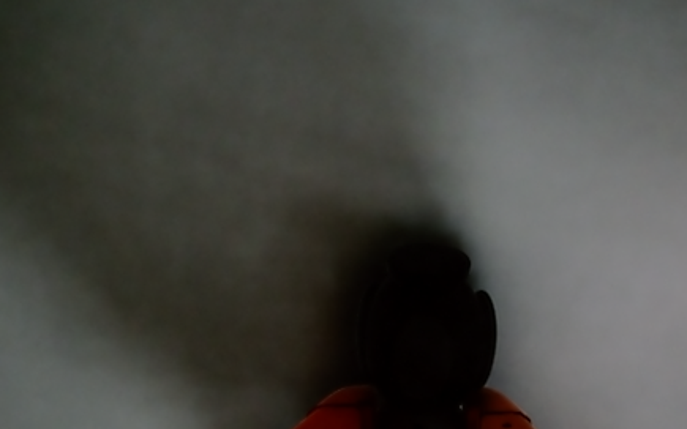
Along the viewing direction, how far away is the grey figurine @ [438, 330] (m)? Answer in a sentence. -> I'd say 0.160 metres.
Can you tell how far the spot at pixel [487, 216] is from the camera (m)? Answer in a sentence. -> I'd say 0.168 metres.
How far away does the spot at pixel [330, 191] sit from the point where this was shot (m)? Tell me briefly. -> Roughly 0.167 metres.
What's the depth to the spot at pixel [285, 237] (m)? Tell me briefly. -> 0.171 metres from the camera.
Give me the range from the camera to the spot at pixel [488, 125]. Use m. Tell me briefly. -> Estimated at 0.161 metres.
